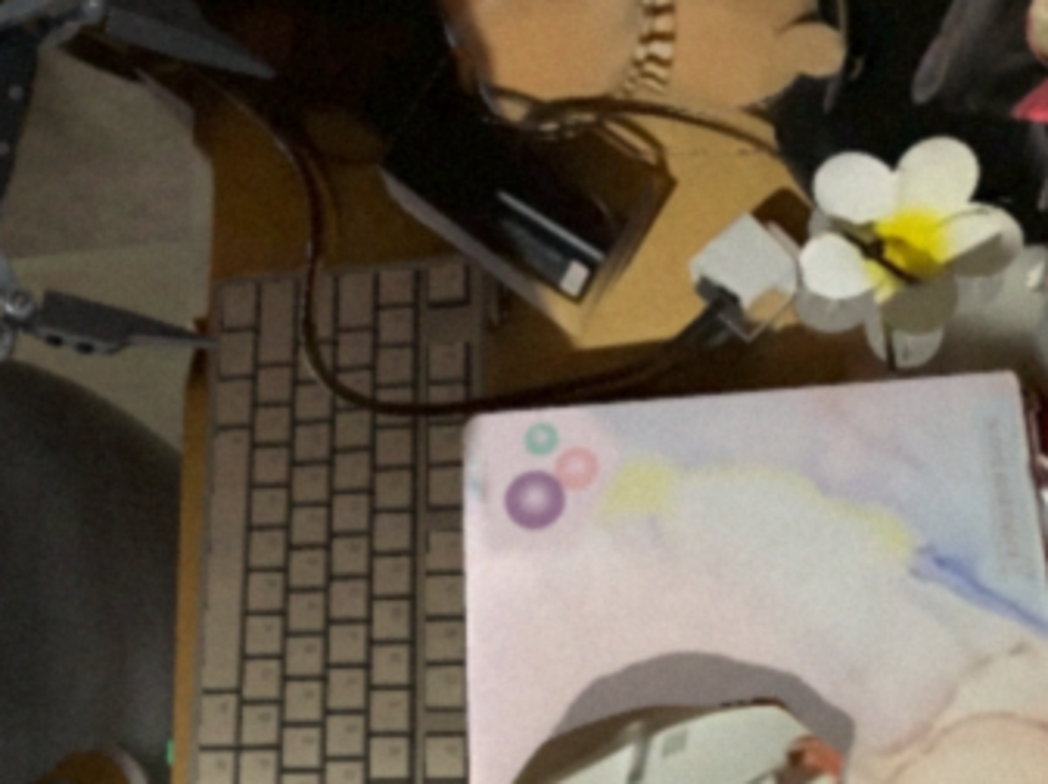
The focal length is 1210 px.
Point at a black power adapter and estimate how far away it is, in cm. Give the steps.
Pixel: (586, 222)
Edge pixels: (405, 118), (622, 258)
Size in pixels = sqrt((622 - 405)**2 + (258 - 118)**2) = 258 px
Real size ~ 11.9 cm
Distance = focal length * real size / size in pixels = 1210 * 11.9 / 258 = 55.8 cm
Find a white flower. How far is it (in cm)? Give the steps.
Pixel: (884, 238)
Edge pixels: (864, 329), (951, 140)
Size in pixels = sqrt((951 - 864)**2 + (329 - 140)**2) = 208 px
Real size ~ 8.5 cm
Distance = focal length * real size / size in pixels = 1210 * 8.5 / 208 = 49.4 cm
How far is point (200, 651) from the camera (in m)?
0.543
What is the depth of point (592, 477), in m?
0.499
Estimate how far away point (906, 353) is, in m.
0.518
